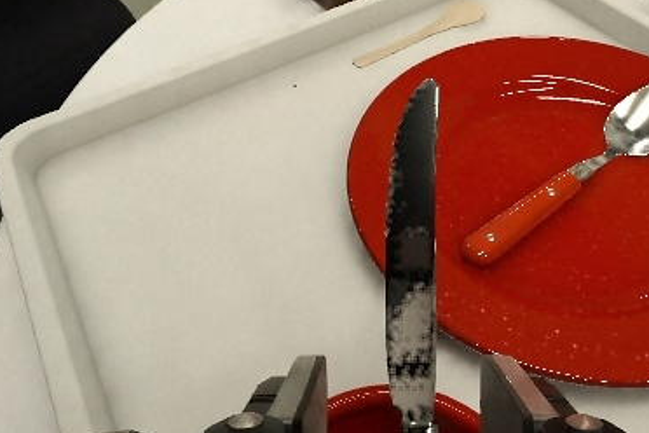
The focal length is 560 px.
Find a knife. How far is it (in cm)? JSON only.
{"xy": [417, 346], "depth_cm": 18.0}
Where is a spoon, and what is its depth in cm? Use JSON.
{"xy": [644, 131], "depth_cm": 36.4}
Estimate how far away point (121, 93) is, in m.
0.37
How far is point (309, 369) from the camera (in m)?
0.12
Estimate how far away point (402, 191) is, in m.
0.18
